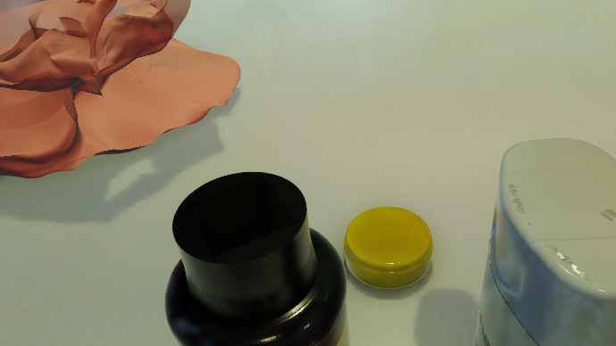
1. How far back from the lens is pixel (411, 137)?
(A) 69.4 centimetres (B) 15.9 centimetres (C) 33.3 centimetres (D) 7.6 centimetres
(C) 33.3 centimetres
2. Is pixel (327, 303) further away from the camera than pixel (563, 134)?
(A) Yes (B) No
(B) No
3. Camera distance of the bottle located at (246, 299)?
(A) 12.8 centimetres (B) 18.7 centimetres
(A) 12.8 centimetres
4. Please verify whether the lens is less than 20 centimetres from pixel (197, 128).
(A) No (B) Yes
(A) No
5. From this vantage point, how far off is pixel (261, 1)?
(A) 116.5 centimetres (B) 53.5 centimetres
(B) 53.5 centimetres
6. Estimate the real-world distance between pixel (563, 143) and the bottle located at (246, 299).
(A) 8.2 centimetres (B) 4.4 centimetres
(A) 8.2 centimetres
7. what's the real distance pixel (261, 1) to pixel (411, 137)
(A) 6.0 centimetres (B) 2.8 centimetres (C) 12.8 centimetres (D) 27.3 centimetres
(D) 27.3 centimetres
